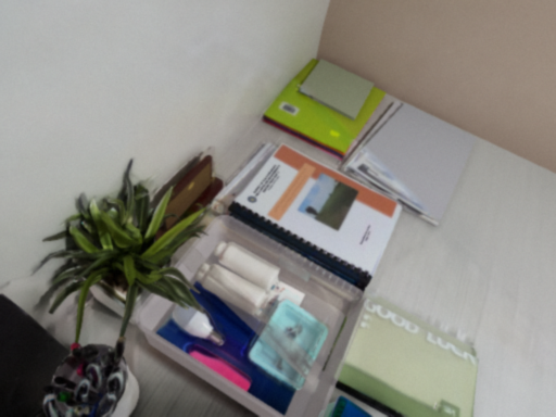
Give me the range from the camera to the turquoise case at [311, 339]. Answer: Looks like 60.3 cm.
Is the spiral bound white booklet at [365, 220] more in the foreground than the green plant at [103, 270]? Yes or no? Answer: No
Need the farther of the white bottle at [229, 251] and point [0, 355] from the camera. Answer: That's the white bottle at [229, 251].
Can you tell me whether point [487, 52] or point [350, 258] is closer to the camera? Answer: Looks like point [350, 258].
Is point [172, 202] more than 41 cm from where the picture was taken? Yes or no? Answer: Yes
